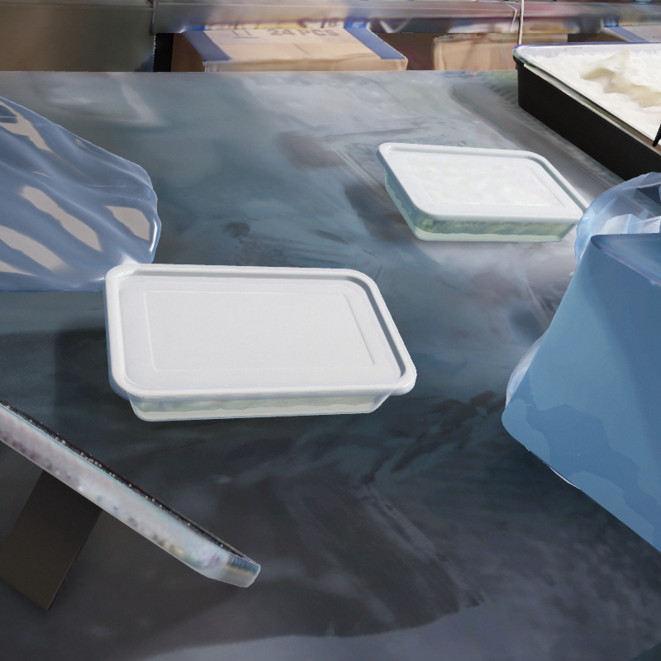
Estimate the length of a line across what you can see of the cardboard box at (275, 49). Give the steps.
Physical size ≈ 23.3 cm
Edge pixels: (172, 50), (394, 49)
Size in pixels = √((394 - 172)² + (50 - 49)²) = 222 px
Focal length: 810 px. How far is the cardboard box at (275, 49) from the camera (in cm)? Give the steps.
Distance from the camera = focal length × physical size / size in pixels = 810 × 23.3 / 222 = 85.0 cm
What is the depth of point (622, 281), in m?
0.349
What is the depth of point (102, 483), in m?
0.289
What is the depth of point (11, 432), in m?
0.300
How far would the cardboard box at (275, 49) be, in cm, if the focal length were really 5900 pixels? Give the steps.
Distance from the camera = focal length × physical size / size in pixels = 5900 × 23.3 / 222 = 619.2 cm
